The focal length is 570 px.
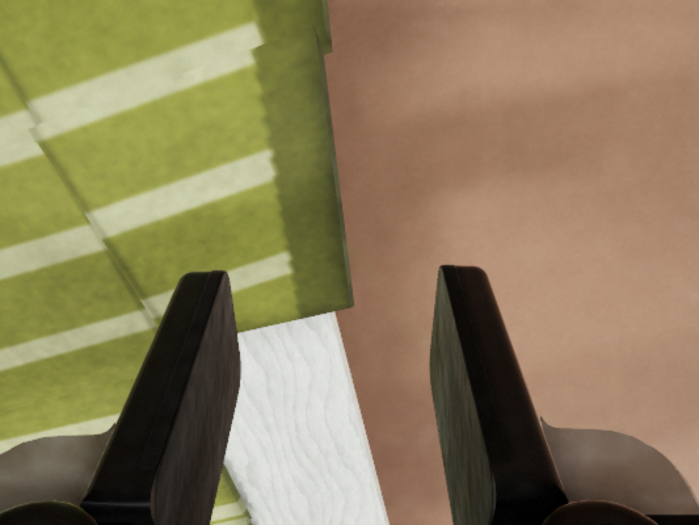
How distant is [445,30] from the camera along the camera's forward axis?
0.736 ft

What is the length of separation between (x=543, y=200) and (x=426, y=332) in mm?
92

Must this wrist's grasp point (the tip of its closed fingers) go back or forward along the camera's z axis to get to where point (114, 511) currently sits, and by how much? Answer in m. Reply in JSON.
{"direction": "back", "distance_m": 0.037}

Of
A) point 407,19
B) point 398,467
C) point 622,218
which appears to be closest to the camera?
point 407,19

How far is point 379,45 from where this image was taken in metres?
0.225

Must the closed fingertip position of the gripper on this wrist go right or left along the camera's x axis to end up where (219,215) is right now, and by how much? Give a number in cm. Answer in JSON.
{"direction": "left", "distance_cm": 2.9}

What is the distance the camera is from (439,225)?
10.74 inches

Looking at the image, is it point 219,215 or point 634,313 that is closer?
point 219,215

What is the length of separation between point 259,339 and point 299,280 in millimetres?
26

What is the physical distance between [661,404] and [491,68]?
0.256 metres

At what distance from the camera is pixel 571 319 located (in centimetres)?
31.6

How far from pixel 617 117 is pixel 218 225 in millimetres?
196

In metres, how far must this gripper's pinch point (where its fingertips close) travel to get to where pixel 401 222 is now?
0.187

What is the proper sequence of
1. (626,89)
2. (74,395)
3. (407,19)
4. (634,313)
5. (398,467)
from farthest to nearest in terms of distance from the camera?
1. (398,467)
2. (634,313)
3. (626,89)
4. (407,19)
5. (74,395)

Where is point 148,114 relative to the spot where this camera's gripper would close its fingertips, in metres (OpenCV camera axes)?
(-0.040, -0.040, 0.035)

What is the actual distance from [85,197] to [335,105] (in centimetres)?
12.8

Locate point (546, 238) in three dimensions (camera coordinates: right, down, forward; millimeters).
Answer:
(97, -12, 284)

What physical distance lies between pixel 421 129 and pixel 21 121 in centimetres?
16.3

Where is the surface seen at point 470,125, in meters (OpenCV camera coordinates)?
(0.052, -0.059, 0.247)

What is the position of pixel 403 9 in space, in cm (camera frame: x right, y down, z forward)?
(2.0, -9.6, 21.8)

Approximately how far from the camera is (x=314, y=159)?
132 mm

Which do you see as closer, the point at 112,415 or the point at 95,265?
the point at 95,265

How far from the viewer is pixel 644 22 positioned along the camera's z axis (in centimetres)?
23.2

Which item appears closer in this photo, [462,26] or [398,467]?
[462,26]

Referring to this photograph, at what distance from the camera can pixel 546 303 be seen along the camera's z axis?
0.308 m

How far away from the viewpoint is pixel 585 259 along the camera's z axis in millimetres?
294

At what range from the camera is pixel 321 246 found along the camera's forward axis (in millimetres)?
144
